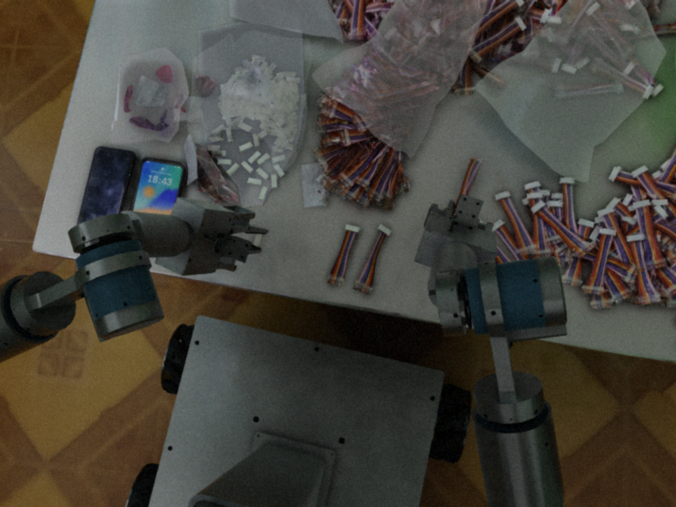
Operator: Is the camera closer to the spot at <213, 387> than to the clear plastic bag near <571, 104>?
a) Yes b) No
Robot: b
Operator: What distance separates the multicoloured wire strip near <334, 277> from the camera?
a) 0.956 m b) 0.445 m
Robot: a
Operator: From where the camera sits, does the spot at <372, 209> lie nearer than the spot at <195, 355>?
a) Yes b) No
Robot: a
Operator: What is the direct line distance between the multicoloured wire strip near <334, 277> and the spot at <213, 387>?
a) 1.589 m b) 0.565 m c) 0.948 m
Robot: b
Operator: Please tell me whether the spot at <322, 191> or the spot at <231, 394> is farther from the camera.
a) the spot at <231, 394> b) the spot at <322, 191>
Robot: a
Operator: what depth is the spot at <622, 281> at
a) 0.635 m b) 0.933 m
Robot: b
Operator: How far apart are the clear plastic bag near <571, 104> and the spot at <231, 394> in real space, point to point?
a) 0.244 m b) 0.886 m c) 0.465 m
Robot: b
